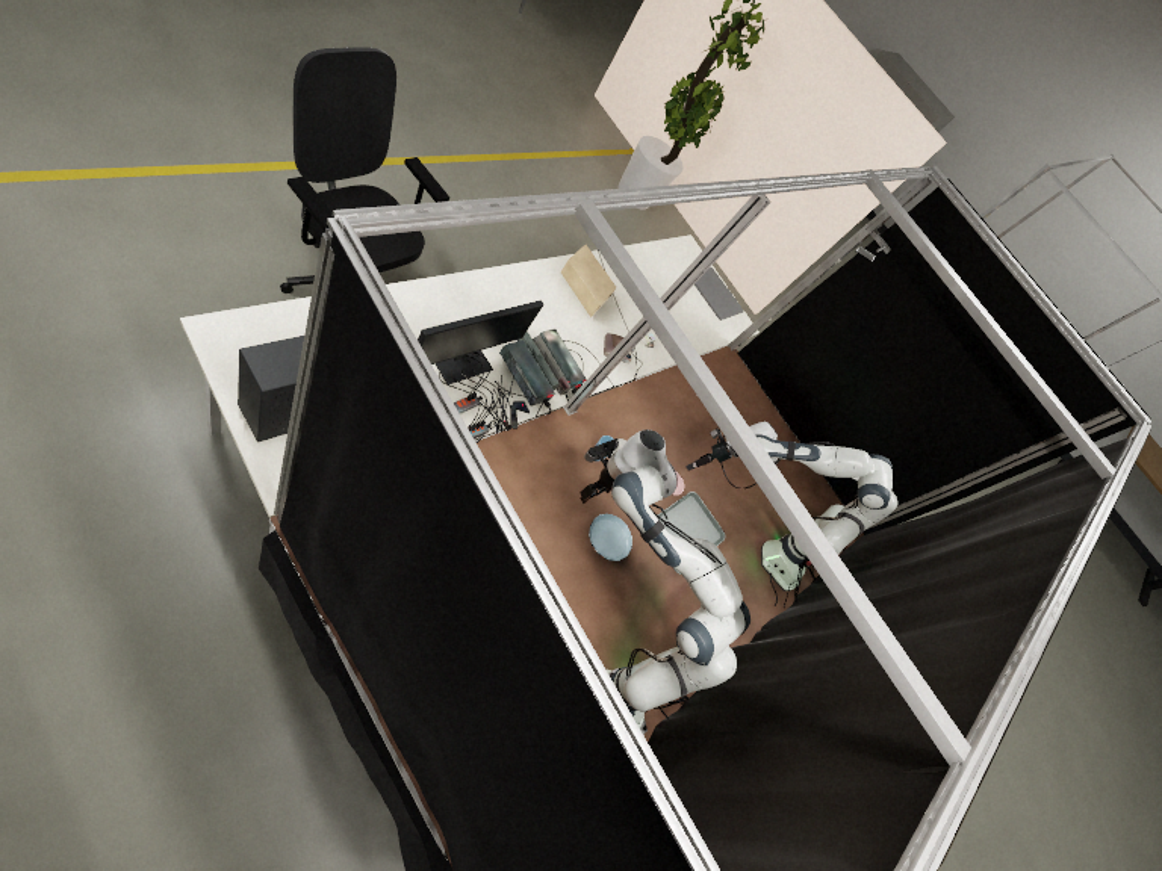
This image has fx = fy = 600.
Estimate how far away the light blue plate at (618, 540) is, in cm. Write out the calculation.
True span ≈ 18.4 cm
Opposite edges: (593, 520), (627, 553)
Apparent span = sqrt((627 - 593)^2 + (553 - 520)^2) = 47 px
Depth = focal length * true span / apparent span = 600 * 18.4 / 47 = 234.9 cm
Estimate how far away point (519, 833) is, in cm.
107.7
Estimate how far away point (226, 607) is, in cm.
224.5
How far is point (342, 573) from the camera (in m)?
1.426
